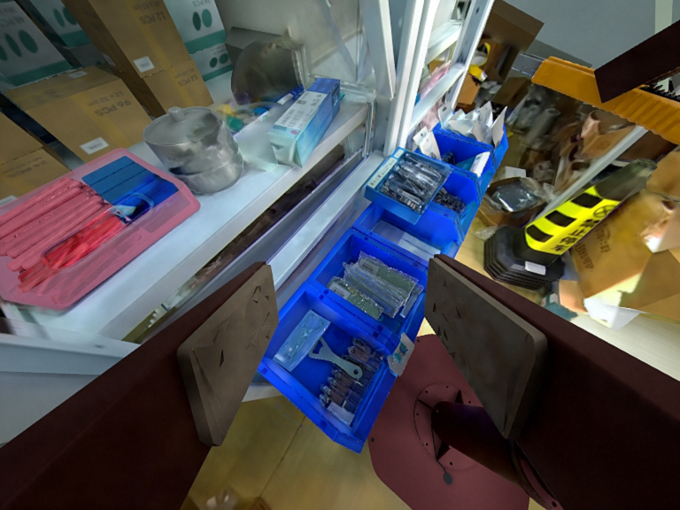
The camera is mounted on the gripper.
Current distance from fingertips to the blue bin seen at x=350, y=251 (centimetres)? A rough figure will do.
Distance is 32 cm.
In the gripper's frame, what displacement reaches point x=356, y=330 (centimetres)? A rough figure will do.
The gripper should go 2 cm right, 16 cm down and 18 cm forward.
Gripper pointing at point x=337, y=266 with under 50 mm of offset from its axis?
no
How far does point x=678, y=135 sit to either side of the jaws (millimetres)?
Maybe 205 mm right.
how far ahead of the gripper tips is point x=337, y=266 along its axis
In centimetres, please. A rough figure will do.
Close to 28 cm.
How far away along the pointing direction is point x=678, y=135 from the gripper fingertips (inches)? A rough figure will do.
Estimated 3 in.
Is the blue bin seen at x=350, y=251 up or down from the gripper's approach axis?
You'd move down.
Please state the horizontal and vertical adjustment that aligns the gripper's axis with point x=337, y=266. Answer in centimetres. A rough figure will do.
The sideways and vertical offset from the gripper's axis to point x=337, y=266 is 1 cm left and 10 cm down.
